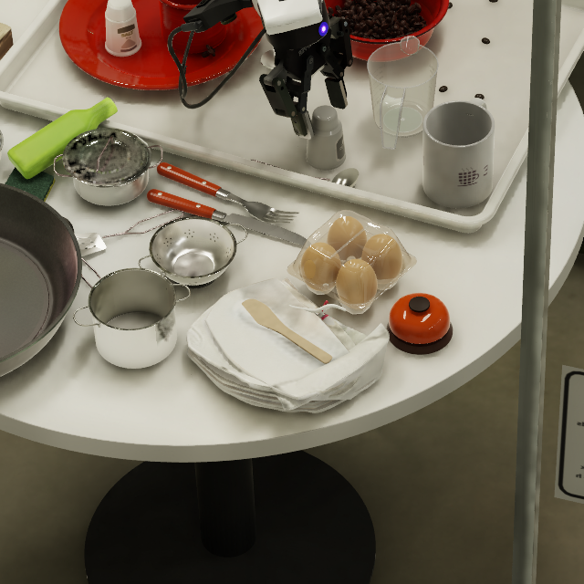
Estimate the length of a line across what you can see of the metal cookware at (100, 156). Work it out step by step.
Actual size ≈ 10.0 cm
Opposite edges: (62, 156), (147, 156)
Size in pixels = 147 − 62 = 85 px
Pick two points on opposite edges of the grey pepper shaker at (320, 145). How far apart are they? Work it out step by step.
Actual size ≈ 4.4 cm
Opposite edges: (306, 148), (343, 143)
Size in pixels = √((343 − 306)² + (148 − 143)²) = 37 px
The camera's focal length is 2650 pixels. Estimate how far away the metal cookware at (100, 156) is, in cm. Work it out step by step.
Distance = focal length × actual size / size in pixels = 2650 × 10.0 / 85 = 311.8 cm
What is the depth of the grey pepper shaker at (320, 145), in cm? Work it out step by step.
Distance = focal length × actual size / size in pixels = 2650 × 4.4 / 37 = 315.1 cm
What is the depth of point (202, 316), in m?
2.921
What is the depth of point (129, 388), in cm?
288.1
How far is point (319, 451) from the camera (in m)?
3.761
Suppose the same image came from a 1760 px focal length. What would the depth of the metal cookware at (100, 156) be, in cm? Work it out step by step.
Distance = focal length × actual size / size in pixels = 1760 × 10.0 / 85 = 207.1 cm
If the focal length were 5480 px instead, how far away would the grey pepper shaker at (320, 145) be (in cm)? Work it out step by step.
Distance = focal length × actual size / size in pixels = 5480 × 4.4 / 37 = 651.7 cm
